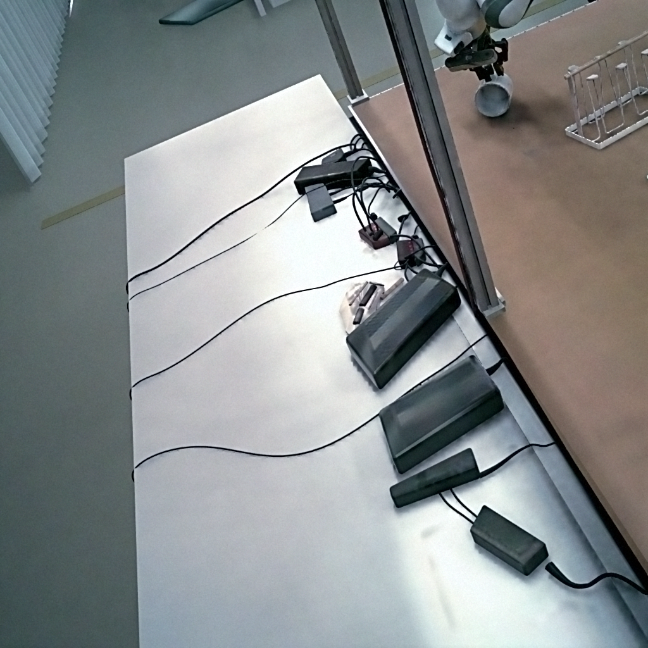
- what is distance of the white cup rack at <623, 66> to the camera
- It's about 1.96 meters away.
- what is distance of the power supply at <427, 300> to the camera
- It's about 1.77 meters away.
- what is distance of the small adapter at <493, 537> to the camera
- It's about 1.30 meters away.
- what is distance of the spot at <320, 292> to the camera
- It's about 2.01 meters away.
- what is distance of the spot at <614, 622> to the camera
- It's about 1.16 meters away.
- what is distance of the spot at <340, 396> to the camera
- It's about 1.71 meters away.
